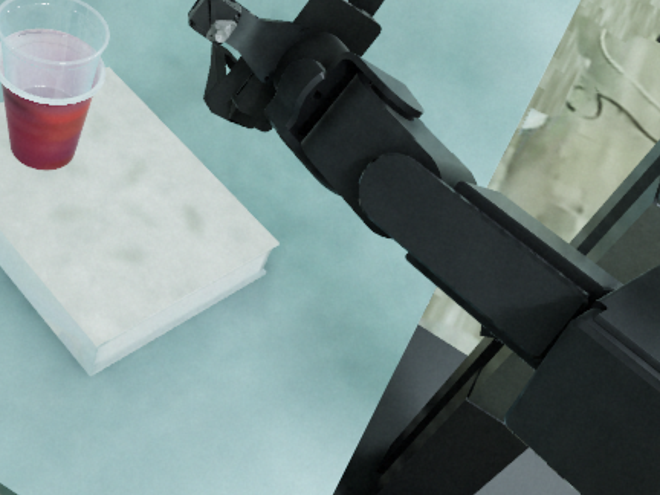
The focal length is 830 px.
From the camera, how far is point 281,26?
0.554 meters

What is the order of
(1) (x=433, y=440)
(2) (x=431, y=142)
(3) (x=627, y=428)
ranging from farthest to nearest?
1. (1) (x=433, y=440)
2. (2) (x=431, y=142)
3. (3) (x=627, y=428)

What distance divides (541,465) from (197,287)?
2.806ft

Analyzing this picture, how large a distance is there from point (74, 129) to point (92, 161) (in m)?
0.050

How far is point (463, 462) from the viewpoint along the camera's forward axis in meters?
0.916

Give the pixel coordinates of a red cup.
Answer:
[31, 121]

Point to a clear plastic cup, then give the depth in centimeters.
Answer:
(60, 29), 57.5 centimeters

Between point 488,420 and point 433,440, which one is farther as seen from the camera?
point 433,440

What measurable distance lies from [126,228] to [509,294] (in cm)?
28.7

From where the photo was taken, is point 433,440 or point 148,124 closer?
point 148,124

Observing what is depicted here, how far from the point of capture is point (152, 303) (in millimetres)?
565

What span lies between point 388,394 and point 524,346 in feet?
2.737

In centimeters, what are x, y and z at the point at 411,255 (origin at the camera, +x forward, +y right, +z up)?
(49.0, 4.7, -0.5)

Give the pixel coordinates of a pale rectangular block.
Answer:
[127, 275]

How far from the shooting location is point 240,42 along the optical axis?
54.8cm

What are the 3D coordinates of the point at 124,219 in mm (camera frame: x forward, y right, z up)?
(603, -150, 21)

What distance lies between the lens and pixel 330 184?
20.63 inches

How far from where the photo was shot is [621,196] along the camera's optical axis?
2.491 feet

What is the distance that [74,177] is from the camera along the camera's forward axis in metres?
0.611

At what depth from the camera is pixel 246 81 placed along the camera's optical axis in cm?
58.4
